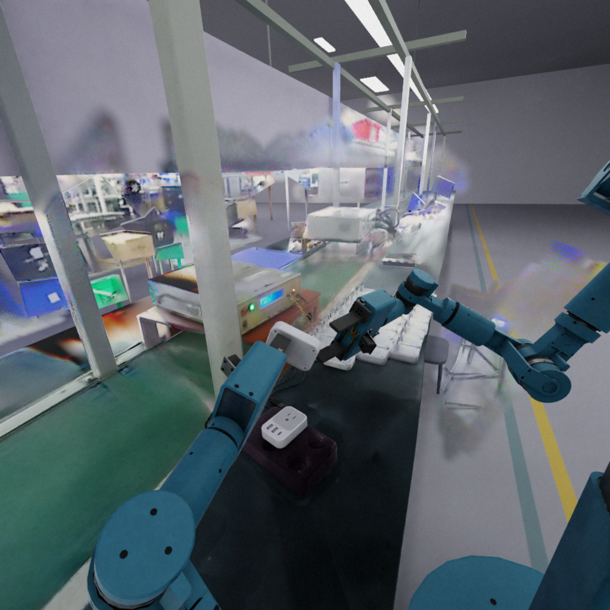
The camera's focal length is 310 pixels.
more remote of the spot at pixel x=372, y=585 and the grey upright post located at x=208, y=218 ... the grey upright post located at x=208, y=218
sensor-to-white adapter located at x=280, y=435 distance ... 586 millimetres
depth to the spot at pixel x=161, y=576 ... 182 millimetres
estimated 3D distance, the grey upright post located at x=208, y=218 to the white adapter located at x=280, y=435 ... 416 millimetres
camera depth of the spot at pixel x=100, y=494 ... 563 millimetres
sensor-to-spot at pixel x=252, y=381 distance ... 338 millimetres
